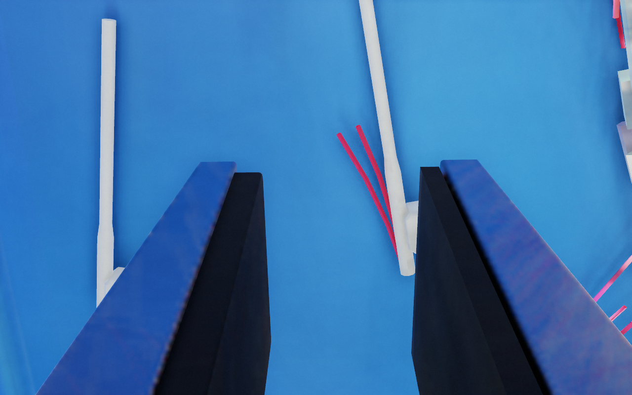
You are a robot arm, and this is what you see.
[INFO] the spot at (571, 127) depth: 12.0 centimeters.
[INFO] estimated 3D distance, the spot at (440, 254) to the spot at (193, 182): 2.6 centimeters.
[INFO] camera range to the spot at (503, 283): 4.8 centimeters.
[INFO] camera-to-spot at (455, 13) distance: 11.2 centimeters.
